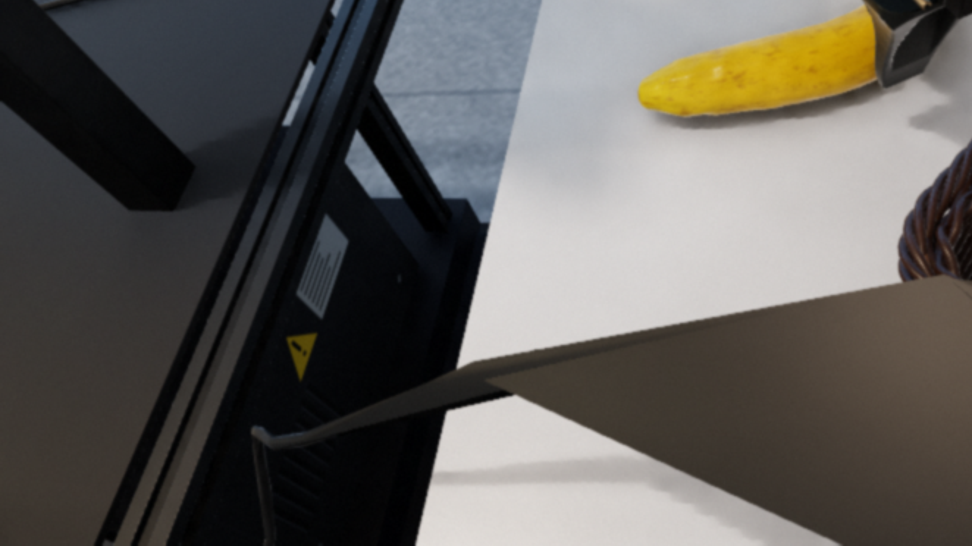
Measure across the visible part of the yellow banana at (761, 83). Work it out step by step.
Real span ≈ 3.5 cm
Endpoints: (749, 41), (769, 108)
Apparent span = √((769 − 749)² + (108 − 41)²) = 70 px
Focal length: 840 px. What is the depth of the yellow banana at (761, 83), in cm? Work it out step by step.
Depth = focal length × real span / apparent span = 840 × 3.5 / 70 = 42.0 cm
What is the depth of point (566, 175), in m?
0.44
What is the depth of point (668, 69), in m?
0.43
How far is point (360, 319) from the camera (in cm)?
89.9
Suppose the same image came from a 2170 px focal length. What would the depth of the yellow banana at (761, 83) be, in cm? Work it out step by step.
Depth = focal length × real span / apparent span = 2170 × 3.5 / 70 = 108.5 cm
